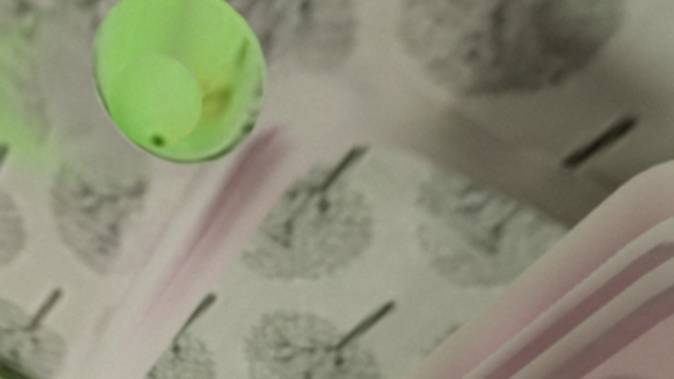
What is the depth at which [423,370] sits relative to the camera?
0.735 ft

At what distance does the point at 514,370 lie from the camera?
0.155 m

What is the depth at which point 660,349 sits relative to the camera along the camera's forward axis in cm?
22.1

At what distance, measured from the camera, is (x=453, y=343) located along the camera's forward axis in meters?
0.218

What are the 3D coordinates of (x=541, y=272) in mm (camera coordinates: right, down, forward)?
(54, 23, 197)

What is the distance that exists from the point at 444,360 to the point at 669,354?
0.219 feet

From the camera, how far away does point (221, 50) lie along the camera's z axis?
190 millimetres

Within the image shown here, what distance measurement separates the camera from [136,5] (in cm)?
19.0

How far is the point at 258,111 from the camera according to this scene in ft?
0.658

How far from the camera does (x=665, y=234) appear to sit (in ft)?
0.452

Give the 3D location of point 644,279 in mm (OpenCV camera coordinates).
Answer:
(56, 17, 138)

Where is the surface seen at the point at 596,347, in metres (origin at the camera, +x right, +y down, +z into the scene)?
(0.049, 0.030, 0.140)

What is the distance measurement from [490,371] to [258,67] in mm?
99

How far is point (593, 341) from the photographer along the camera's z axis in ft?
0.458

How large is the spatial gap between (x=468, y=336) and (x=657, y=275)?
3.20 inches
